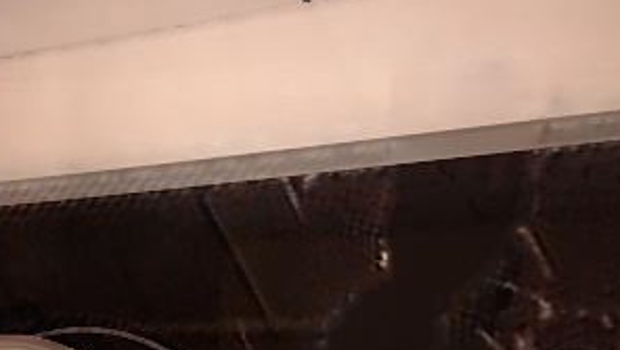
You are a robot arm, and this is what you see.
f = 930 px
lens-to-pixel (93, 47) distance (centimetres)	24.0
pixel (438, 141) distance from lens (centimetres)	19.9
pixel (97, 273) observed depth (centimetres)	21.8
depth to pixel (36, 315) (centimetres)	22.0
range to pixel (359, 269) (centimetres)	19.7
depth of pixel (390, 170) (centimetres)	20.1
